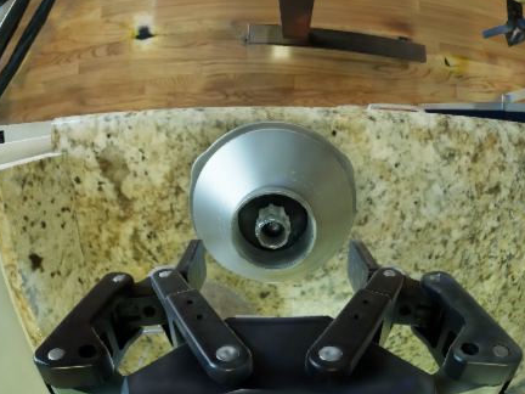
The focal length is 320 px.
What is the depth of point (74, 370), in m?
0.06
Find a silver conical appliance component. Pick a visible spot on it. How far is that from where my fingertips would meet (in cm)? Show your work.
Where the fingertips would meet: at (277, 249), depth ≈ 17.2 cm
Silver conical appliance component: at (293, 186), depth ≈ 20.6 cm
Ahead = object depth - fingertip depth = 20.6 - 17.2 = 3.4 cm
Right of the fingertips ≈ 1.1 cm
Down from the fingertips ≈ -3.4 cm
Distance = √(ahead² + right² + down²) = √(3.4² + 1.1² + (-3.4)²) = 4.9 cm
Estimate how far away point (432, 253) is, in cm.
29.6
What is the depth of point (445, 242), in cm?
29.4
